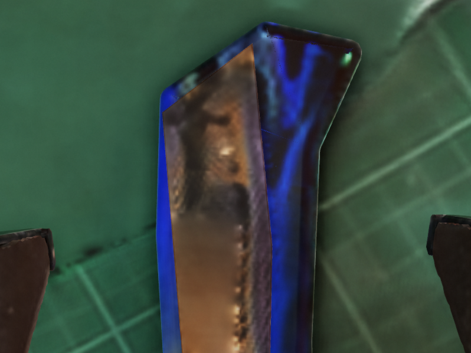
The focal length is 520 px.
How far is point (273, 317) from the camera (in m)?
0.11
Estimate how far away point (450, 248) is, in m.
0.08
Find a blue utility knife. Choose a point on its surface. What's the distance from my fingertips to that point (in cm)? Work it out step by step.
Where the fingertips would meet: at (237, 231), depth ~ 8.6 cm
Blue utility knife: at (268, 171), depth ~ 10.9 cm
Ahead = object depth - fingertip depth = 10.9 - 8.6 = 2.3 cm
Right of the fingertips ~ 0.7 cm
Down from the fingertips ~ -1.0 cm
Distance = sqrt(ahead**2 + right**2 + down**2) = sqrt(2.3**2 + 0.7**2 + (-1.0)**2) = 2.6 cm
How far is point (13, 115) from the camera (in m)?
0.12
